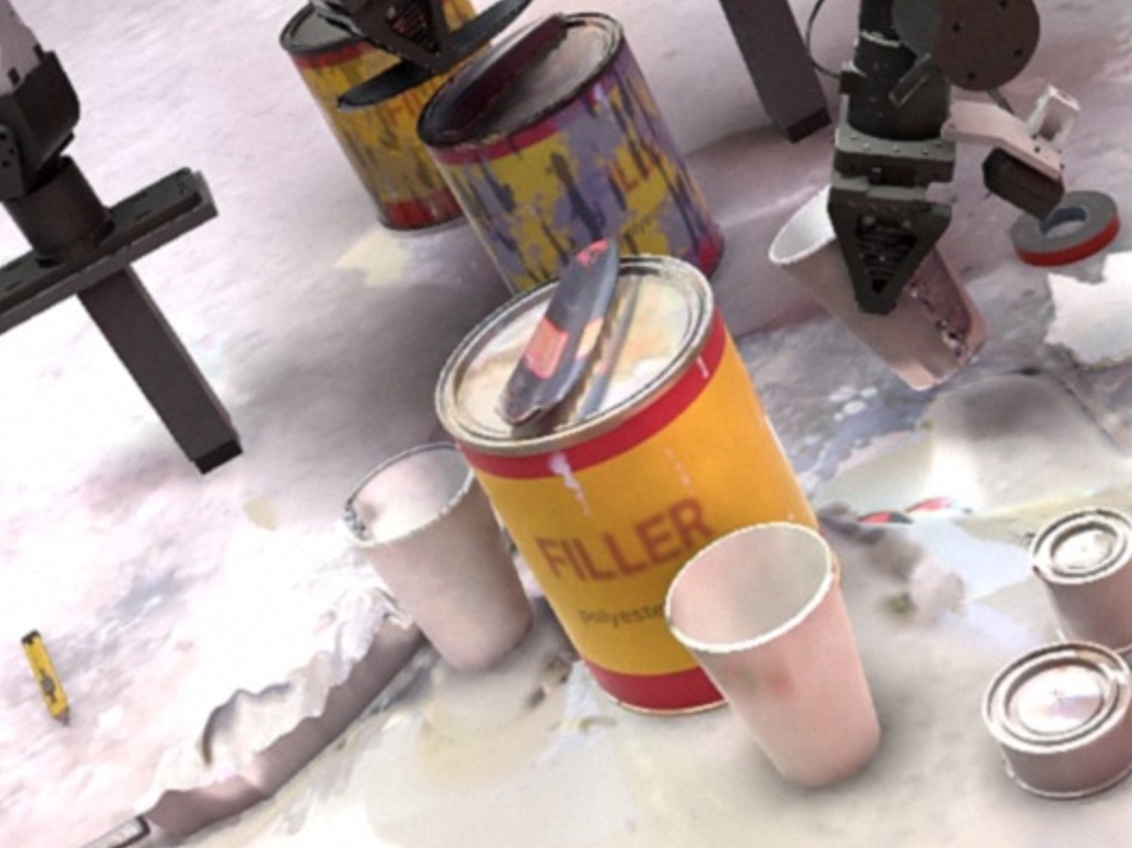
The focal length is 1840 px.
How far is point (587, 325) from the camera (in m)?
1.006
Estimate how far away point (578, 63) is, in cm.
134.1
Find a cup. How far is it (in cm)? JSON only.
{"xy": [761, 582], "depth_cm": 95.7}
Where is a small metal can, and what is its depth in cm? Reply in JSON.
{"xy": [1083, 587], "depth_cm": 90.9}
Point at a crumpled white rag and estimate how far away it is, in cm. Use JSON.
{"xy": [207, 786], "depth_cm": 110.6}
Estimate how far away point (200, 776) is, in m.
1.109
